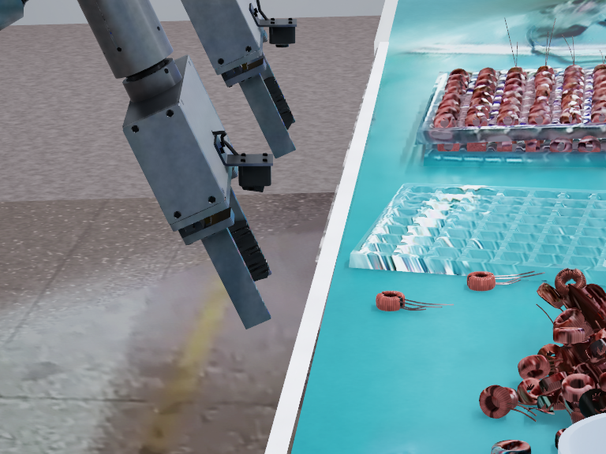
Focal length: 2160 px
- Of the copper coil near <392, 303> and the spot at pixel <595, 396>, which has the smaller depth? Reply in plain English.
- The spot at pixel <595, 396>.
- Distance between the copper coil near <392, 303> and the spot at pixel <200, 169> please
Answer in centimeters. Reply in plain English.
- Approximately 54 cm.
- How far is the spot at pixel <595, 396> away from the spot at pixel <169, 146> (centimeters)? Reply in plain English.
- roughly 43 cm
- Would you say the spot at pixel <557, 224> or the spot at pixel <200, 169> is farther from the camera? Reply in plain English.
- Looks like the spot at pixel <557, 224>.
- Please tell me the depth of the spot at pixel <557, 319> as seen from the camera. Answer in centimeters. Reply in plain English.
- Approximately 185 cm.
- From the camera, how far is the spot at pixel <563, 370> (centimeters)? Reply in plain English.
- The depth is 181 cm.
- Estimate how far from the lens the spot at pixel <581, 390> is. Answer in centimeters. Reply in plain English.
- I'd say 172 cm.
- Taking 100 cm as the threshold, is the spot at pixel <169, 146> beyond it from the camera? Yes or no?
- Yes.
